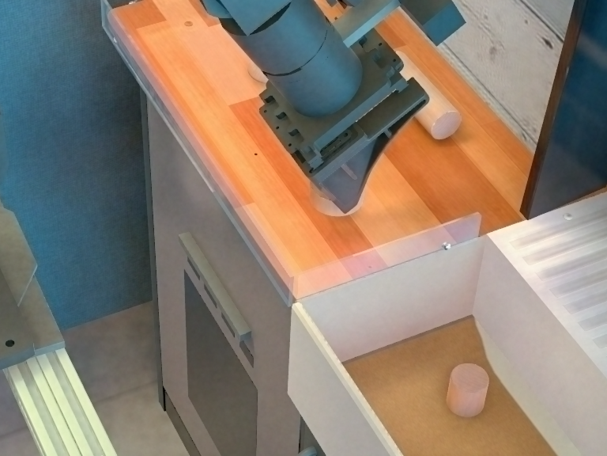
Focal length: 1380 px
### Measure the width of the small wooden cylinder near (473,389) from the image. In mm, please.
The breadth of the small wooden cylinder near (473,389) is about 28 millimetres.

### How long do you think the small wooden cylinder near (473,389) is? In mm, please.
The maximum extent of the small wooden cylinder near (473,389) is roughly 41 millimetres.

